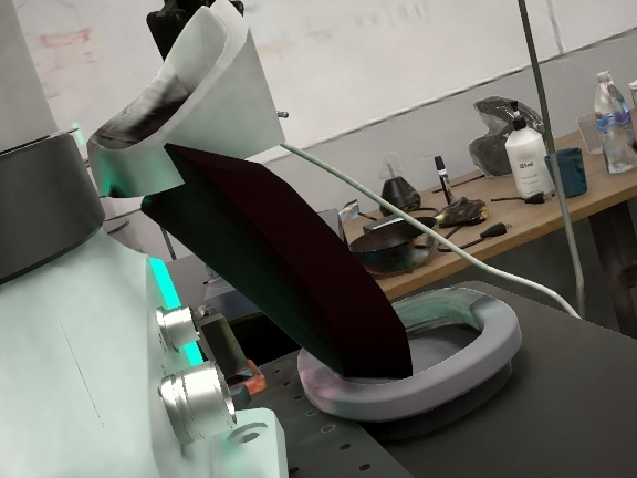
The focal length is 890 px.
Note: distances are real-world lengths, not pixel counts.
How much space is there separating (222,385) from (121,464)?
6.8 centimetres

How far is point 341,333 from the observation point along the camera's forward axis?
393 millimetres

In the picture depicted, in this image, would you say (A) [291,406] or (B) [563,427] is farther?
(A) [291,406]

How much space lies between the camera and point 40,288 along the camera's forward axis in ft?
0.887

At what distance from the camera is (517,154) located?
173.4 centimetres

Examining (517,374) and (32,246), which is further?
(517,374)

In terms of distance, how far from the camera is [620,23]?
227.7cm

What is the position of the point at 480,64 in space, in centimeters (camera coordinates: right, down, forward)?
(40.2, -43.2, 218.7)

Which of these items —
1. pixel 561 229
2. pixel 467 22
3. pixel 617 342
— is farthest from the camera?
pixel 561 229

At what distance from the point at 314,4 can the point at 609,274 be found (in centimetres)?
94.2

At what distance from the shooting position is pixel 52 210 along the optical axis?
28.5 cm

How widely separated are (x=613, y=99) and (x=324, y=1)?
28.38 inches

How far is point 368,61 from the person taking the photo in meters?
2.109

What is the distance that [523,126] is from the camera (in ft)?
5.695

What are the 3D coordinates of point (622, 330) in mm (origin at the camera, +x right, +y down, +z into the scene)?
(741, 223, 2139)

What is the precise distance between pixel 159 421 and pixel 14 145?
0.333 feet

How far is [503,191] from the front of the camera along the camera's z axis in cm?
188.7
